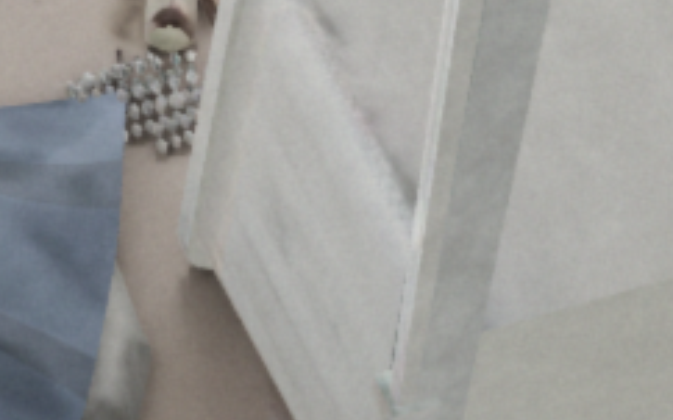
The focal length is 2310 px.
Operator: What distance separates point (x=393, y=123) from the camera (metres)?
Robot: 1.76 metres
Operator: What distance separates point (x=329, y=318) from the camera (metres)?
Robot: 1.91 metres
Operator: What distance separates point (x=251, y=287) from the camera (metres)?
Robot: 2.08 metres
